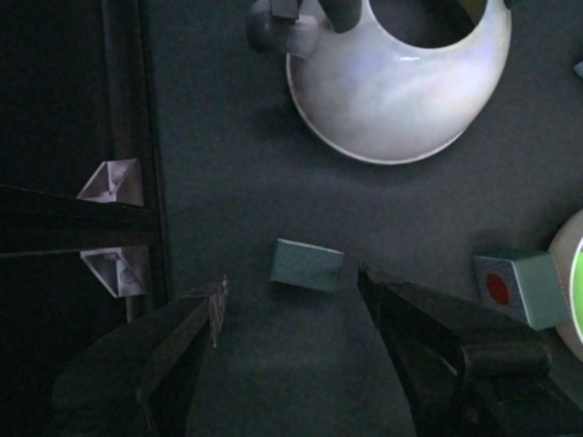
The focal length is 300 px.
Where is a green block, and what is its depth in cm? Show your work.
Location: (318, 262)
Opposite edges: (272, 258), (341, 273)
Size in pixels = √((341 − 272)² + (273 − 258)²) = 71 px
Physical size ≈ 3.7 cm
Distance from the camera = focal length × physical size / size in pixels = 300 × 3.7 / 71 = 15.6 cm
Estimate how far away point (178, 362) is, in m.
0.110
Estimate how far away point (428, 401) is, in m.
0.097
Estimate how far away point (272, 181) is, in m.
0.195
